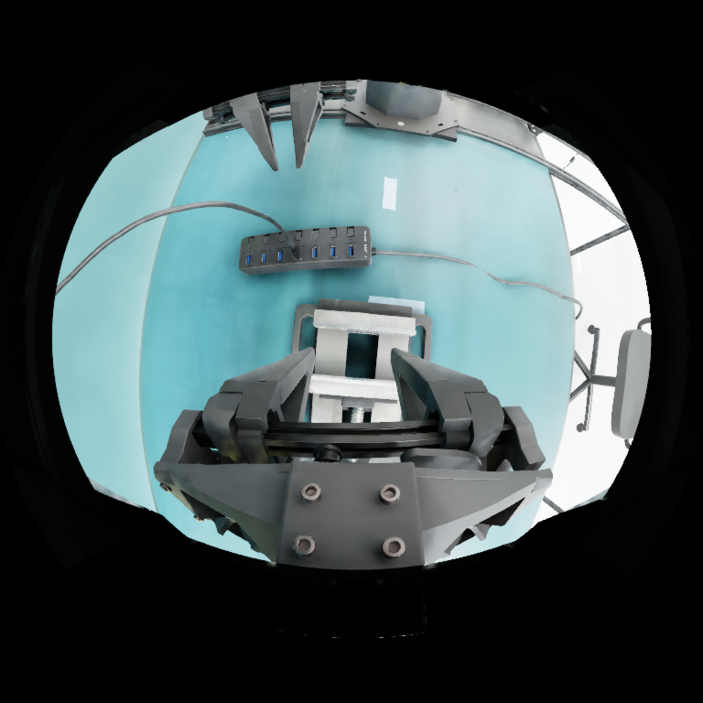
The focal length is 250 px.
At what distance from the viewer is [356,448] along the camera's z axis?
0.088 m

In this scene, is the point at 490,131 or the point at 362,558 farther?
the point at 490,131

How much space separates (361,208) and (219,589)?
357 mm

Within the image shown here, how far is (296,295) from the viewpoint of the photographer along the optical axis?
0.296m

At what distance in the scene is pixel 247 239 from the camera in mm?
273

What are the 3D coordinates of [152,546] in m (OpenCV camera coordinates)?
(-0.012, 0.012, 0.008)

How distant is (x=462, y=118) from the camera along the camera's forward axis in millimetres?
297

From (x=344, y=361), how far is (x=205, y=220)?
307 millimetres

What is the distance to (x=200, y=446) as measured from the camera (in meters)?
0.087

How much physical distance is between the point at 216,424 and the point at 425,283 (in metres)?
0.281

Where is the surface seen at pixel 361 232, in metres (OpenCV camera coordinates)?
(0.011, -0.140, 0.268)

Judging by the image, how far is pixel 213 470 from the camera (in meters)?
0.061

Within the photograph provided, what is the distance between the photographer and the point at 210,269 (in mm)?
298

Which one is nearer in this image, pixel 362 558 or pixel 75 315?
pixel 362 558

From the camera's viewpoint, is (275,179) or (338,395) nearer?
(338,395)

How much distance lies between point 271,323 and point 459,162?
38.5 cm

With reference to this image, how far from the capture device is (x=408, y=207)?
0.293 meters
